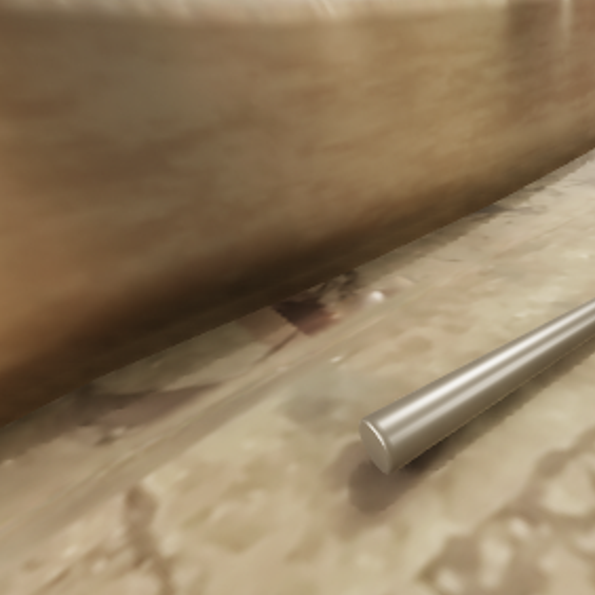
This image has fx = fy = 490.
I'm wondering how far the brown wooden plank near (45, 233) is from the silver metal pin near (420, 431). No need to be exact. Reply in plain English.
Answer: About 6 in.
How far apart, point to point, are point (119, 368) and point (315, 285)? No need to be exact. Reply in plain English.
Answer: Roughly 4 in.
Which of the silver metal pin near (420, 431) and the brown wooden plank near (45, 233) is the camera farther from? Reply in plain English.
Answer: My answer is the brown wooden plank.
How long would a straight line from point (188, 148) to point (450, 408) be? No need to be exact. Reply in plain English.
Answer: They're about 6 in apart.
